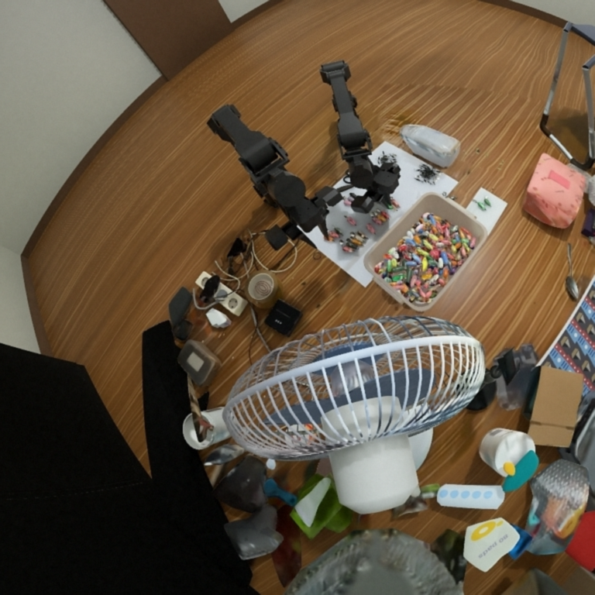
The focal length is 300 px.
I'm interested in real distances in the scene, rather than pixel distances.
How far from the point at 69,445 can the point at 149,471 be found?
0.989 ft

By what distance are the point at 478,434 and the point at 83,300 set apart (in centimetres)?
167.0

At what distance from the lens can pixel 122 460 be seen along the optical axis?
30.70 inches

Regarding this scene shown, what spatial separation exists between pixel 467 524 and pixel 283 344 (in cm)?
72.1

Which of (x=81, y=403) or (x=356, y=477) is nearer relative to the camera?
(x=356, y=477)

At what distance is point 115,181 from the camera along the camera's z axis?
4.915ft

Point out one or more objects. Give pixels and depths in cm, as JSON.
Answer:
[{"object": "small black box", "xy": [287, 319], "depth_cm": 83.2}, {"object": "translucent plastic tub", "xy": [473, 226], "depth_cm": 69.5}, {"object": "pink pouch", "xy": [552, 208], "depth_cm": 62.5}, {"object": "white desk fan", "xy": [390, 446], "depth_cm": 30.9}]

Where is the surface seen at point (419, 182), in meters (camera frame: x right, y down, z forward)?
(0.392, -0.369, 0.863)

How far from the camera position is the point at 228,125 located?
559 mm

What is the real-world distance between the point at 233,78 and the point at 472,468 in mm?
2150

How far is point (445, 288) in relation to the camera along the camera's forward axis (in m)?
0.657

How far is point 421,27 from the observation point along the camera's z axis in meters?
1.187

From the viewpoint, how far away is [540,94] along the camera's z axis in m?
0.814

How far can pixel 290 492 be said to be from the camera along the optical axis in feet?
2.274

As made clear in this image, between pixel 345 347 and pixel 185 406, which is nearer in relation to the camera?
pixel 345 347

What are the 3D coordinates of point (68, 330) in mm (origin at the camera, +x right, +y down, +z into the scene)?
(-1162, 167, 1212)

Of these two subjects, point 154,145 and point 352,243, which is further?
point 154,145

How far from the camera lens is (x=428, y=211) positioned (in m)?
0.800
